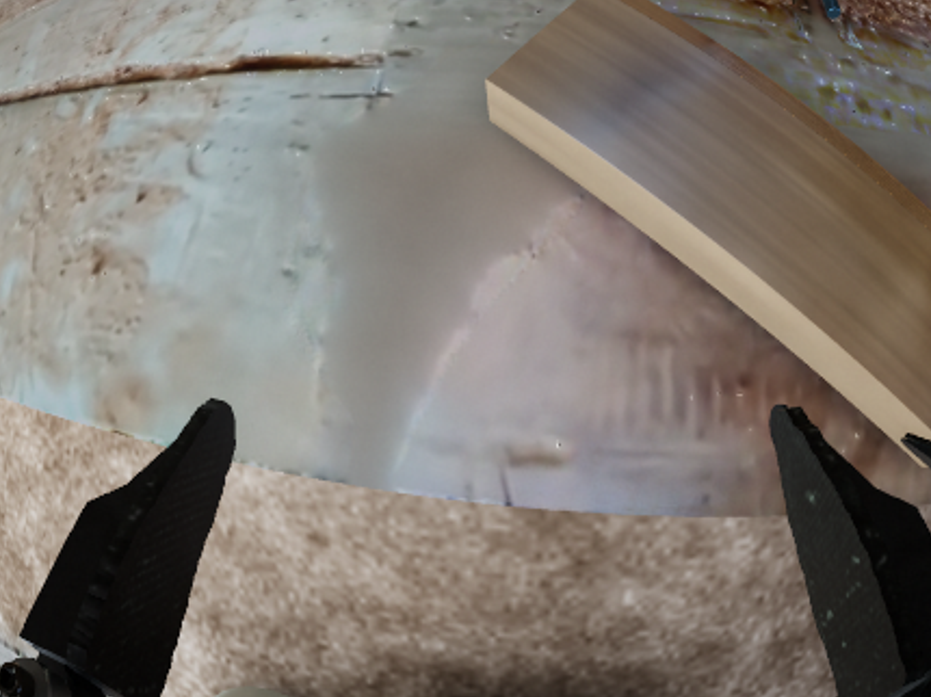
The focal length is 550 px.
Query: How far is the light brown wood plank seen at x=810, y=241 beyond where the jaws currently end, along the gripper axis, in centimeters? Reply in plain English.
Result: The light brown wood plank seen at x=810, y=241 is 7.5 cm ahead.
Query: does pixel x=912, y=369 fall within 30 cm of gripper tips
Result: yes
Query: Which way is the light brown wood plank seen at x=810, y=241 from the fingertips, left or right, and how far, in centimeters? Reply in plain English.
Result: It comes to 11.0 cm to the right.
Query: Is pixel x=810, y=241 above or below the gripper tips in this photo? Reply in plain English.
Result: Pixel x=810, y=241 appears above the gripper tips in the photo.
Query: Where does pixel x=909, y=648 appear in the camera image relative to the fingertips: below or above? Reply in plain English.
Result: Pixel x=909, y=648 appears below the fingertips in the camera image.
